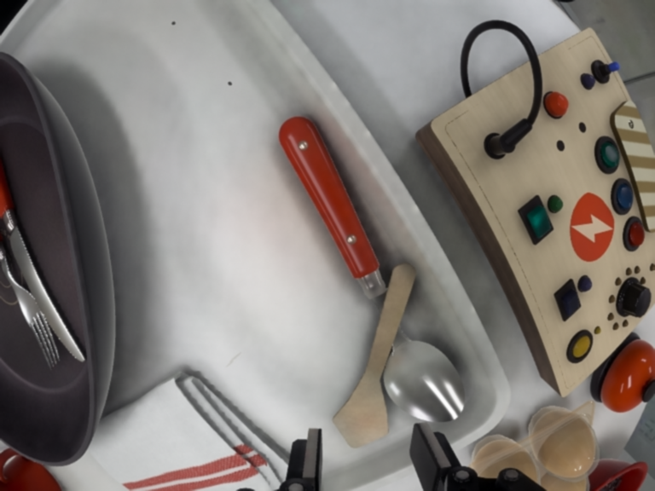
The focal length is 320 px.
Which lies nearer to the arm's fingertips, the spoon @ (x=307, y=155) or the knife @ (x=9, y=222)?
the spoon
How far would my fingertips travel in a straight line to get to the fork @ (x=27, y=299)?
roughly 25.6 cm
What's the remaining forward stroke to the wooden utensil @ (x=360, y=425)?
roughly 4.1 cm
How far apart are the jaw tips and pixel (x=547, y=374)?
roughly 12.9 cm
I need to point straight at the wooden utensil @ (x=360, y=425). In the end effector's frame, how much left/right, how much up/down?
right by 0.2 cm and down by 2.1 cm
